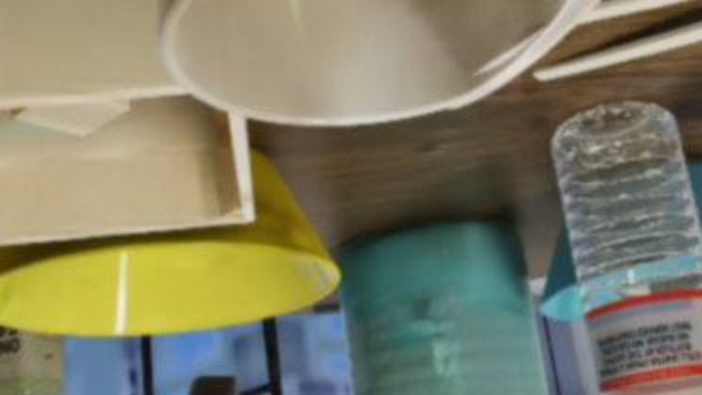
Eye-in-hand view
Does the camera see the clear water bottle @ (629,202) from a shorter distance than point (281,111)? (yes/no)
no

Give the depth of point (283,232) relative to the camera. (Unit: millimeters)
approximately 445 millimeters

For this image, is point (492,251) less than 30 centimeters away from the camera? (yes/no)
no

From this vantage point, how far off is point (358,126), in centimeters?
approximately 49.3 centimeters

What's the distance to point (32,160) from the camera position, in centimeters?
approximately 41.3 centimeters

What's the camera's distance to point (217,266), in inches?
approximately 22.3 inches

